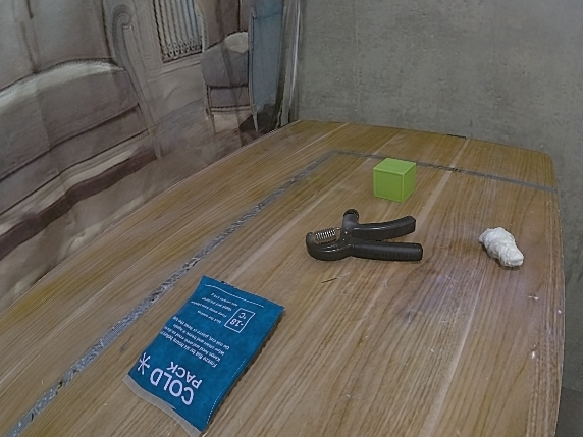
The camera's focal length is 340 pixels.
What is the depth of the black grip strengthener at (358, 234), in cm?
46.1
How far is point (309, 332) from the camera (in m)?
0.343
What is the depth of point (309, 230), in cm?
49.7
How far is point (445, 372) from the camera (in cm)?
29.2
